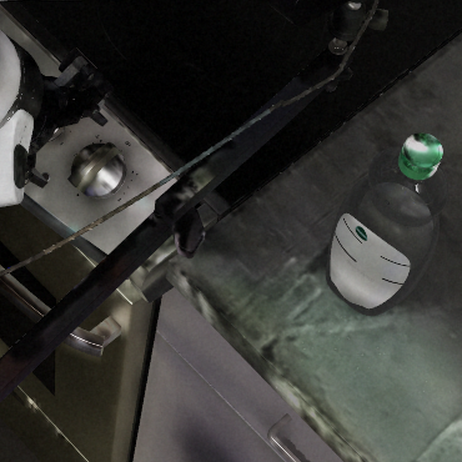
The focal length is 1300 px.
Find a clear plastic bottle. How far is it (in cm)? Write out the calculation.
Location: (402, 211)
Endpoints: (339, 209), (433, 255)
Size in the image = sqrt((433 - 339)^2 + (255 - 209)^2) = 105 px
Real size ≈ 8.7 cm
Depth = focal length * real size / size in the image = 1300 * 8.7 / 105 = 107.7 cm
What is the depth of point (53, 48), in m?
1.257
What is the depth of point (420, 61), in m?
1.298
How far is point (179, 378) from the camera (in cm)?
139.6
